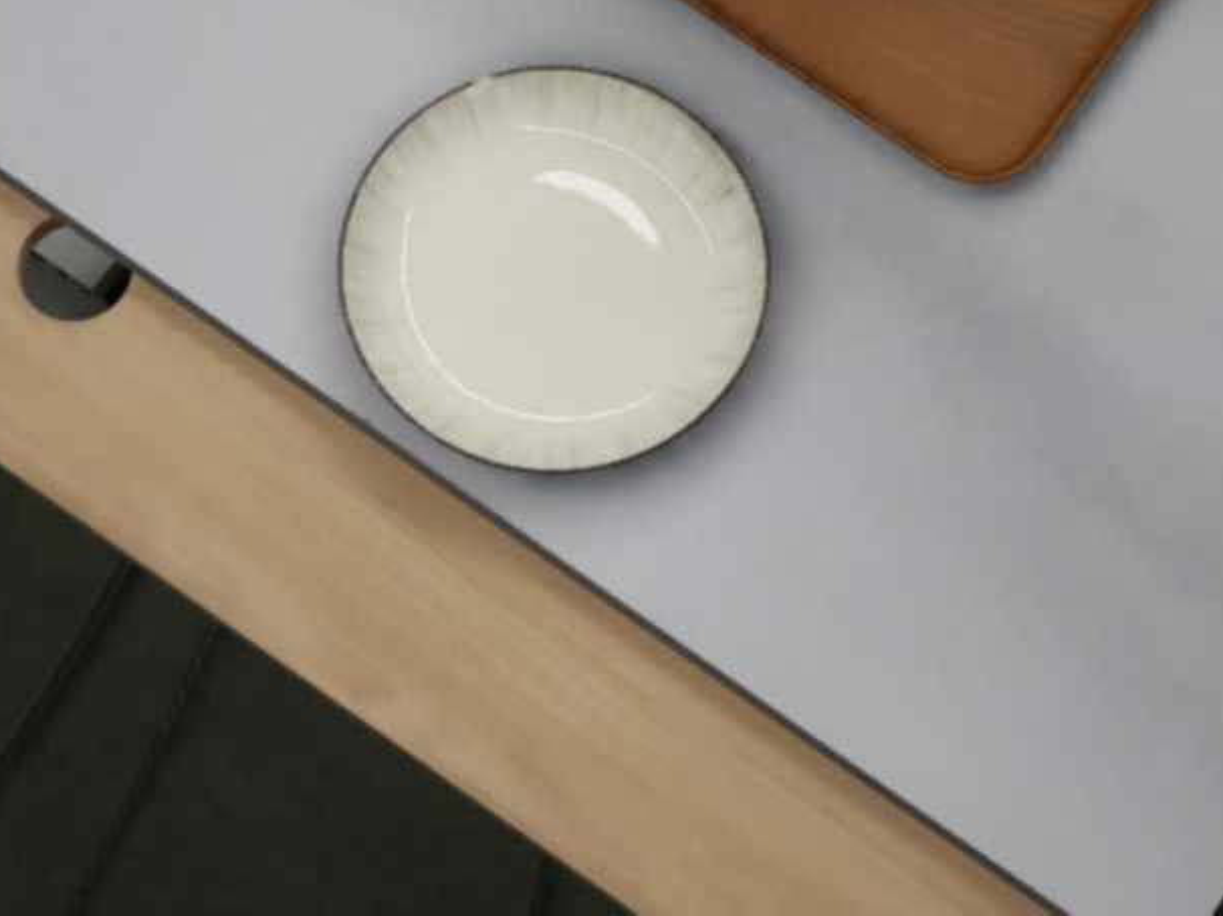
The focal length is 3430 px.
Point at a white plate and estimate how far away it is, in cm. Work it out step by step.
Location: (479, 269)
Edge pixels: (405, 418), (702, 122)
Apparent span = √((702 − 405)² + (418 − 122)²) = 419 px
Physical span ≈ 18.1 cm
Depth = focal length × physical span / apparent span = 3430 × 18.1 / 419 = 148.2 cm
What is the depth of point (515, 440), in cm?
143.9
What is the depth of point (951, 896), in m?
1.418
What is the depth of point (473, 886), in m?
2.043
